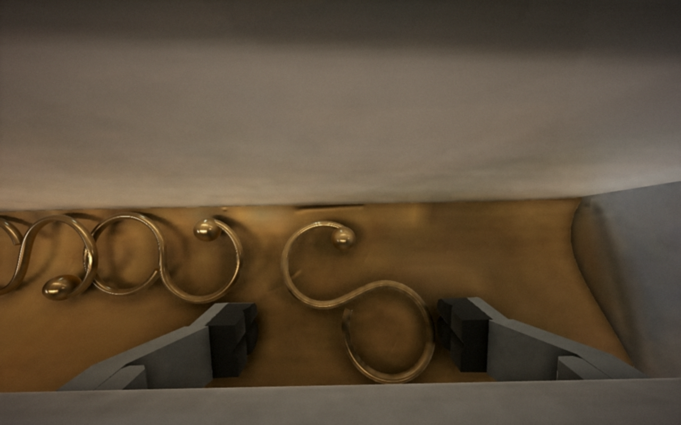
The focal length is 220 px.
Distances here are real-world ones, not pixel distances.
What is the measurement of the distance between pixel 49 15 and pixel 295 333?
0.314 feet

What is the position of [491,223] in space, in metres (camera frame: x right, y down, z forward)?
(0.075, 0.006, 0.108)

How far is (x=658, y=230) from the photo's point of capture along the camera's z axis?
0.249 ft

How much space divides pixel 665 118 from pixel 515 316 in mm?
92

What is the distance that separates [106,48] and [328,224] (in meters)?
0.08

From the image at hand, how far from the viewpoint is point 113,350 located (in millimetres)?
85

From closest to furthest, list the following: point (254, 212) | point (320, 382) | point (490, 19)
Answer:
point (490, 19), point (320, 382), point (254, 212)

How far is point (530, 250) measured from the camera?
0.11m

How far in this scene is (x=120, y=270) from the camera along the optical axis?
0.10 m

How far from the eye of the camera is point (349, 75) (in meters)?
0.02

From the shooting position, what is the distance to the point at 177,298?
3.77 inches

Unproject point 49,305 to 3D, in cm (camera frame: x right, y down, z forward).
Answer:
(-12.6, 4.0, 9.4)

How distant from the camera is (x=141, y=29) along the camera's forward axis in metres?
0.02

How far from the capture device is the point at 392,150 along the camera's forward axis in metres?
0.04

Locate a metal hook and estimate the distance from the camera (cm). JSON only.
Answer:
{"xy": [342, 235], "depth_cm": 9.0}

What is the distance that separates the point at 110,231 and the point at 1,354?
5.5cm

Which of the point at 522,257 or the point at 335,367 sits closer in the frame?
the point at 335,367

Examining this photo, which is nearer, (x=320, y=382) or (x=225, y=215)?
(x=320, y=382)

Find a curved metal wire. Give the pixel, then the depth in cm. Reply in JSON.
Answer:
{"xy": [209, 225], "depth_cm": 9.1}
